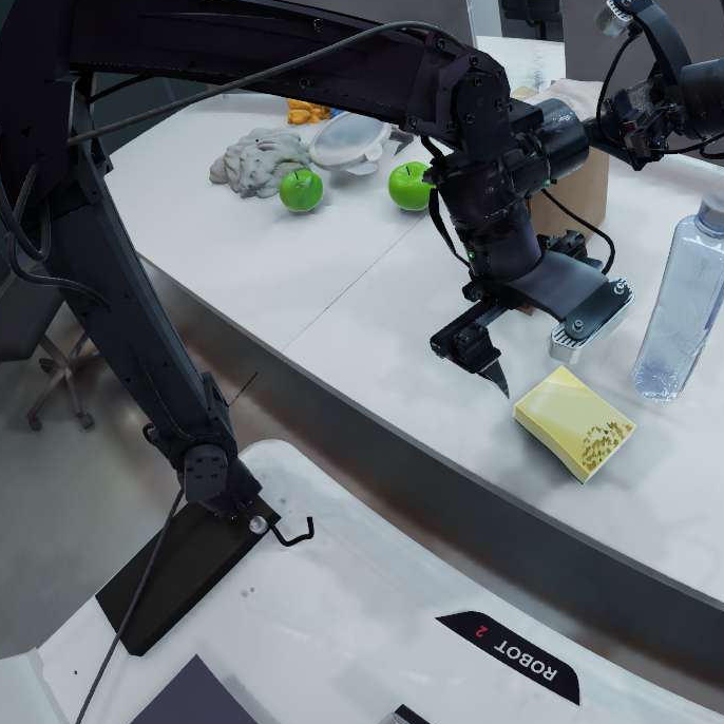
**Estimate the real-world distance between the round food container at (x=356, y=163) and point (x=199, y=559).
Options: 1249 millimetres | 639 millimetres**
639 millimetres

**Estimate the real-world distance between point (x=191, y=674) and the chair at (x=15, y=325).
Options: 1553 millimetres | 3247 millimetres**
1553 millimetres

**Estimate the real-world distance between point (x=465, y=634) and point (x=697, y=114).
Options: 447 millimetres | 153 millimetres | 261 millimetres | 89 millimetres**
447 millimetres

**Estimate the real-world distance between point (x=251, y=535) and point (x=532, y=308).
Options: 779 millimetres | 283 millimetres | 396 millimetres | 556 millimetres**
396 millimetres

**Looking at this photo, is the chair at (x=15, y=325) farther from the camera than the round food container at (x=356, y=163)?
Options: No | Yes**
Yes

**Between point (x=465, y=634) and point (x=251, y=535), which is further from where the shot was taken?
Options: point (x=465, y=634) | point (x=251, y=535)**
point (x=251, y=535)

**Give me the range from the camera to point (x=199, y=559).
Options: 228 millimetres | 406 millimetres**
406 millimetres

**depth from camera for point (x=191, y=674)
Options: 65 millimetres | 310 millimetres | 680 millimetres | 142 millimetres**
310 millimetres

